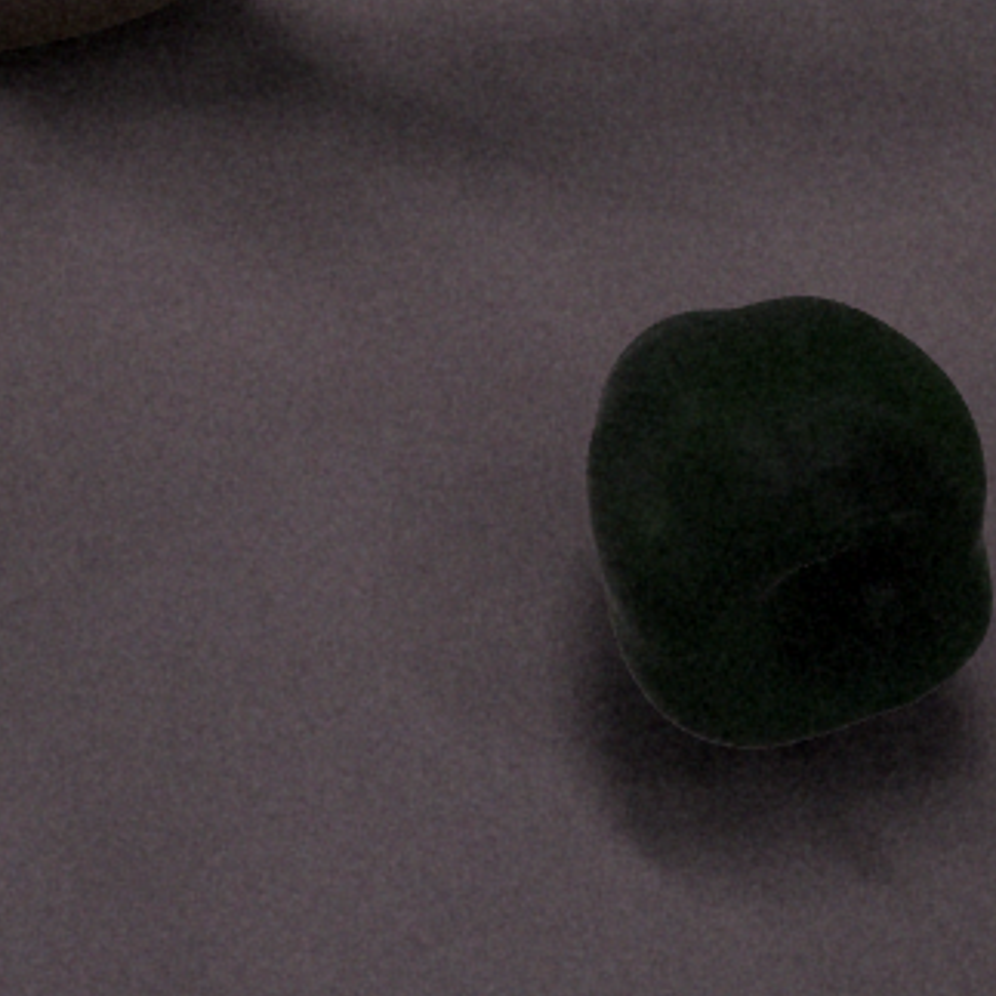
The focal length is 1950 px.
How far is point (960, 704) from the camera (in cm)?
34.5
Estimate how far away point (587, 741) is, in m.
0.336
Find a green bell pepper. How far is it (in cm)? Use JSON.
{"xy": [840, 578], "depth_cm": 31.6}
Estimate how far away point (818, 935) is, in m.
0.295
